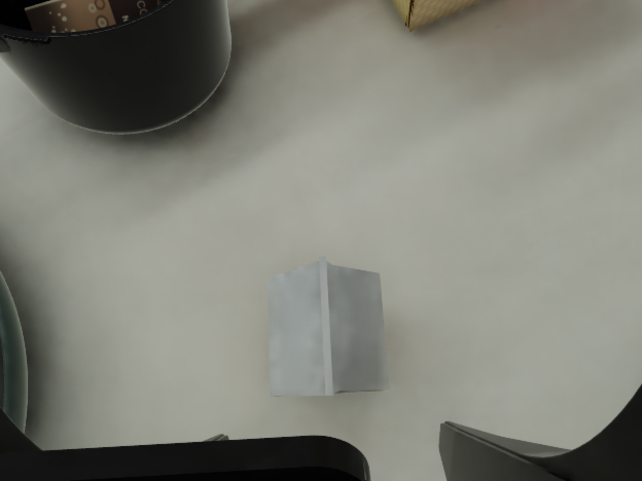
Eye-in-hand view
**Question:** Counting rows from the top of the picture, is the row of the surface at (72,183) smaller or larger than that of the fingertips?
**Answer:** Smaller.

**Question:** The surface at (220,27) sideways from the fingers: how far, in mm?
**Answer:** Left by 49mm.

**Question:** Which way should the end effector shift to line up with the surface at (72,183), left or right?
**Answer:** Left.

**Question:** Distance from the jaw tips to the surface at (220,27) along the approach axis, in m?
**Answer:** 0.157m.

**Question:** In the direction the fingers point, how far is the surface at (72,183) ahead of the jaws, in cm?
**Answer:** 14.8cm.

